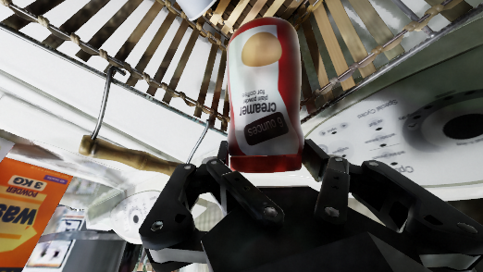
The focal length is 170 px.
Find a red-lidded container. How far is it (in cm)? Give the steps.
Pixel: (269, 76)
Edge pixels: (227, 86), (300, 86)
Span in the image = 300 - 227 = 73 px
Real span ≈ 6.2 cm
Depth = focal length · real span / span in the image = 170 · 6.2 / 73 = 14.4 cm
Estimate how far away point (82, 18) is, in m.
0.13
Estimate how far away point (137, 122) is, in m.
0.33
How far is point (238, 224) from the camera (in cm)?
7.8
